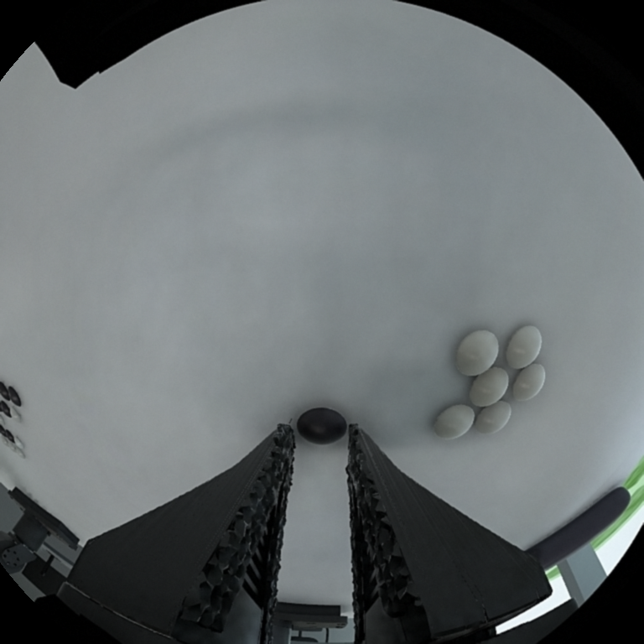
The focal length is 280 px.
How far off is the point at (511, 475) from whoever took this picture, in centimeters?
Answer: 11.1
Depth of the white go stone located at (525, 391) from the viewer, in centimeters?
Answer: 8.5
camera to the point at (460, 374) distance pls
Use centimeters.
Answer: 8.9
Estimate the extra distance from the camera to the point at (135, 382) compared with the point at (314, 90). Use centimeters.
Answer: 3.7
What's the depth of the black go stone located at (324, 428) in this frame, in centimeters?
Answer: 9.1
